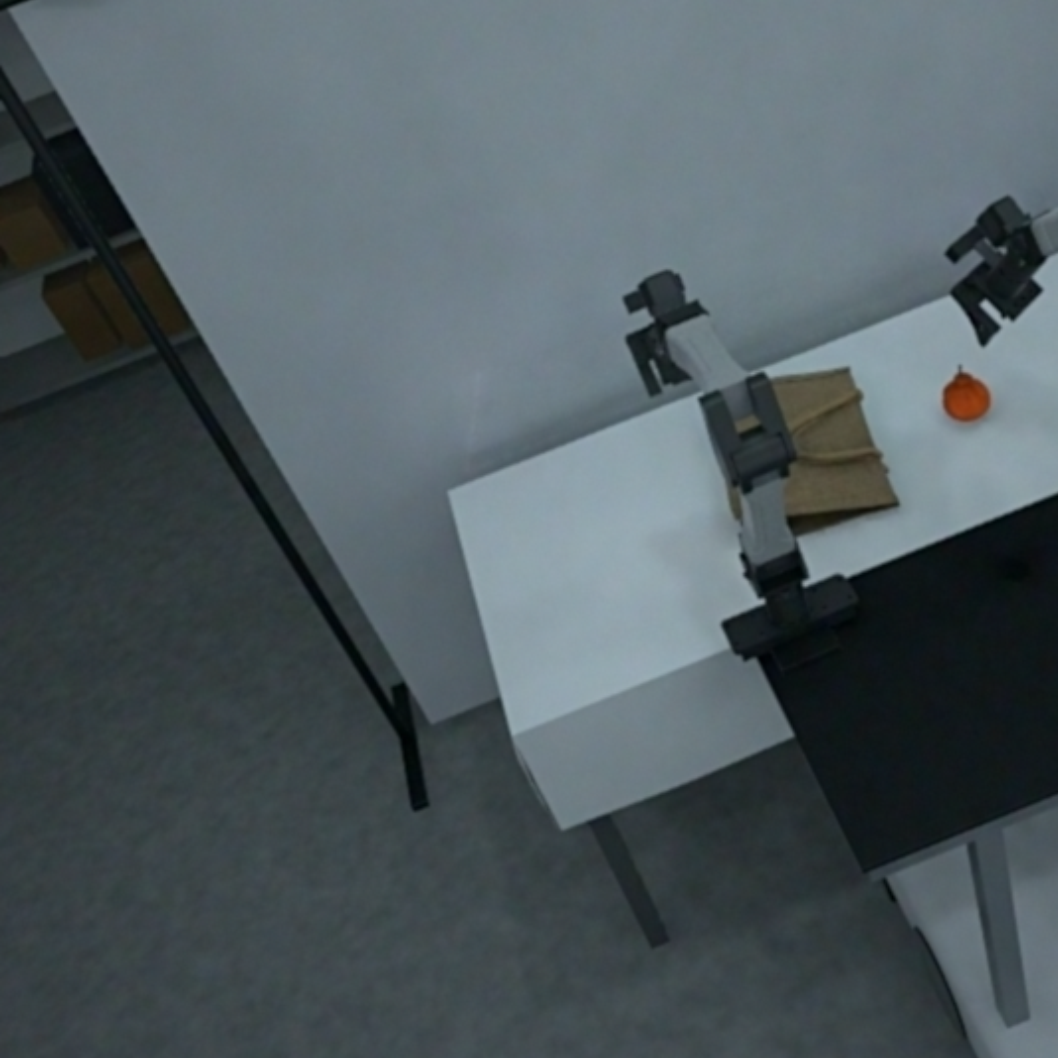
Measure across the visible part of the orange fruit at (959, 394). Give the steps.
Physical size ≈ 8.6 cm
Endpoints: (945, 384), (986, 413)
Size in the image = √((986 − 945)² + (413 − 384)²) = 50 px
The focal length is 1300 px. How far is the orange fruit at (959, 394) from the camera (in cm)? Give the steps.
Distance = focal length × physical size ÷ size in the image = 1300 × 8.6 ÷ 50 = 223.6 cm
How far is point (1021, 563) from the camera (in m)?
1.912
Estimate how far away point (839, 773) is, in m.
1.728
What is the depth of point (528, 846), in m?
2.799
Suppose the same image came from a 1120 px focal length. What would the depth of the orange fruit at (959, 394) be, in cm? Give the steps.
Distance = focal length × physical size ÷ size in the image = 1120 × 8.6 ÷ 50 = 192.6 cm
